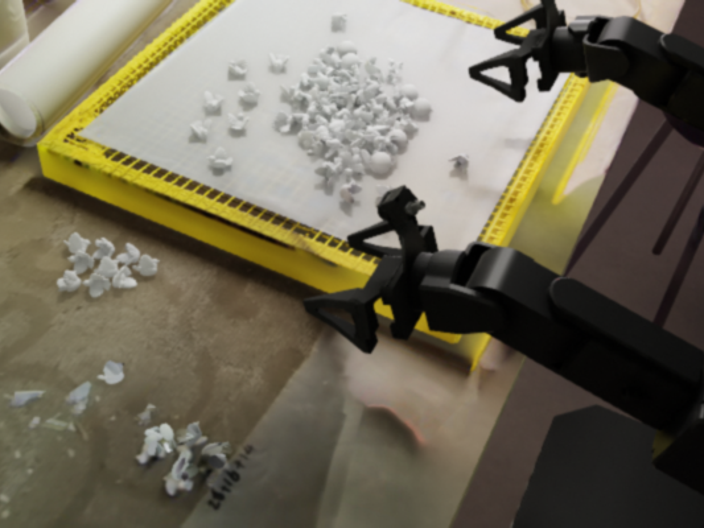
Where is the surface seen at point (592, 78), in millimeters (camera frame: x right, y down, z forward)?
(298, -230, 1173)

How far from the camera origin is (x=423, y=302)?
0.868 m

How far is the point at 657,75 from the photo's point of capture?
1.142 metres

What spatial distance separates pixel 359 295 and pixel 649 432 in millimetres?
1025

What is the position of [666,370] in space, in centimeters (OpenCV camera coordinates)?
(27.1, 9.2, 81.6)

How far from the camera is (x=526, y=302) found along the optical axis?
831mm

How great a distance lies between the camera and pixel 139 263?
46.10 inches

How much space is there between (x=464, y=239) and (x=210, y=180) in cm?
33.7

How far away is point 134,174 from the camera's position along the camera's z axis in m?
1.225

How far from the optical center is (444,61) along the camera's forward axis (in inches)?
57.67

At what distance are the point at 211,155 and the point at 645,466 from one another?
93.5 cm

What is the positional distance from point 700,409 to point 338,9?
0.971 metres

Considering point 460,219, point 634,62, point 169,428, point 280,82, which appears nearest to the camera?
point 169,428

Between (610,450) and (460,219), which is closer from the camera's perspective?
(460,219)

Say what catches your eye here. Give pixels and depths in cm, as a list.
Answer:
- paper roll (56, 61): 130.8 cm

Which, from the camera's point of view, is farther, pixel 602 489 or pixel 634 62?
pixel 602 489

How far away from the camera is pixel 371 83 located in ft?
4.496

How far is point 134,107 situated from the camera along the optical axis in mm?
1328
